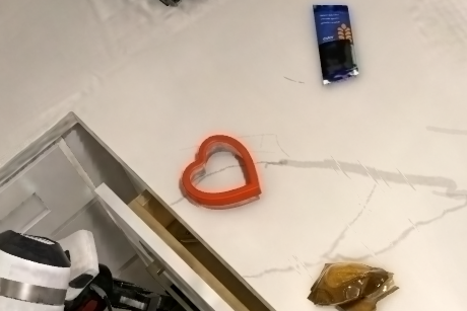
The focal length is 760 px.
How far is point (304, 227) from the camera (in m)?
1.002
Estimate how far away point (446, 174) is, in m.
1.011
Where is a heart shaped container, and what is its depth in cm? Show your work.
Position in the image: (247, 191)
Edges: (209, 136), (227, 208)
Size in pixels = sqrt((227 - 209)^2 + (208 - 136)^2) = 74 px
Actual size: about 10.0 cm
Depth = focal length * actual size / size in pixels = 760 * 10.0 / 74 = 102.7 cm
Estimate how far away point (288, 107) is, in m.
1.073
